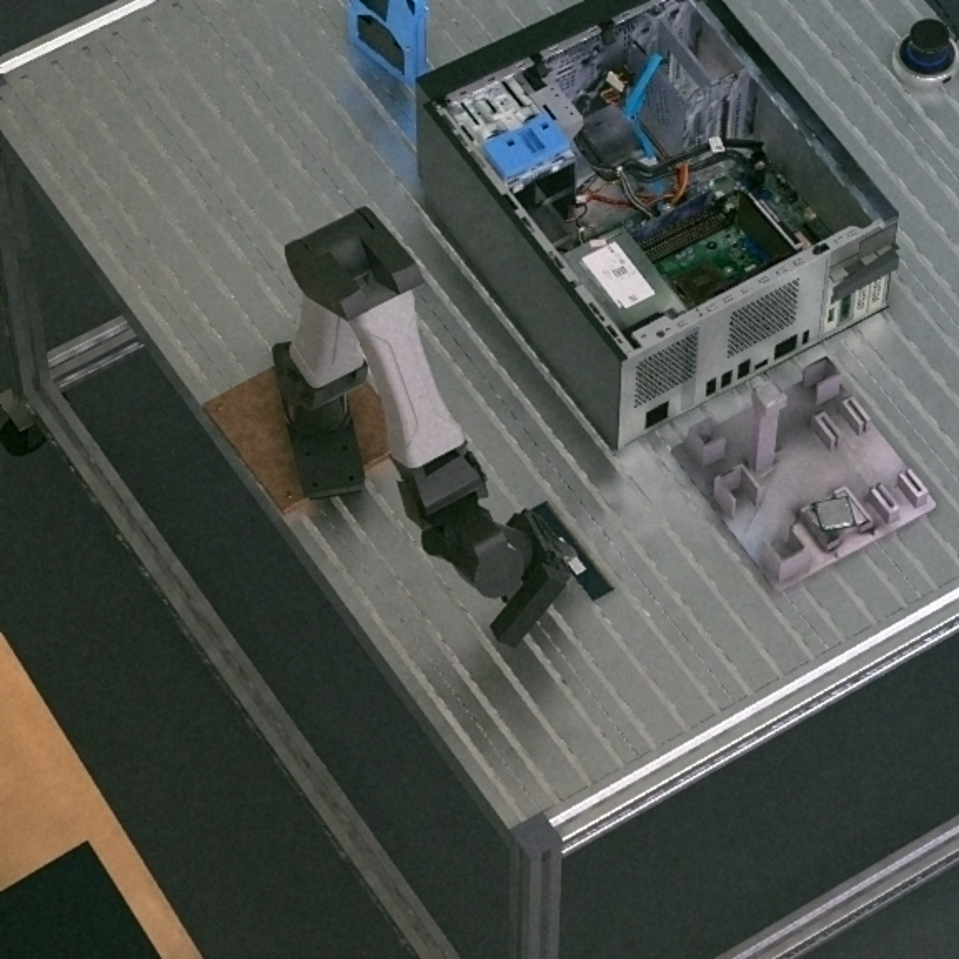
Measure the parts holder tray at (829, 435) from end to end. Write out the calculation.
Physical span ≈ 19.4 cm
Edges: (751, 407), (857, 549)
Apparent span = √((857 - 751)² + (549 - 407)²) = 177 px
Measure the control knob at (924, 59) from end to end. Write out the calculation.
Physical span ≈ 7.5 cm
Edges: (904, 80), (949, 35)
Apparent span = √((949 - 904)² + (80 - 35)²) = 64 px
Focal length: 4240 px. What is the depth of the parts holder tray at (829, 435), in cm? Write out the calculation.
Depth = focal length × physical span / apparent span = 4240 × 19.4 / 177 = 464.7 cm
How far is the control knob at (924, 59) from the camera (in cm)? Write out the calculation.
Depth = focal length × physical span / apparent span = 4240 × 7.5 / 64 = 496.9 cm
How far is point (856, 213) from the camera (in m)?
4.68
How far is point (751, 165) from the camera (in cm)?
477.7
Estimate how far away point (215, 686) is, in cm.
530.1
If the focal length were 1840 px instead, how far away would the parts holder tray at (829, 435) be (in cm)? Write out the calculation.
Depth = focal length × physical span / apparent span = 1840 × 19.4 / 177 = 201.7 cm
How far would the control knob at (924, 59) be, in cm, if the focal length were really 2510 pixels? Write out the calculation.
Depth = focal length × physical span / apparent span = 2510 × 7.5 / 64 = 294.1 cm
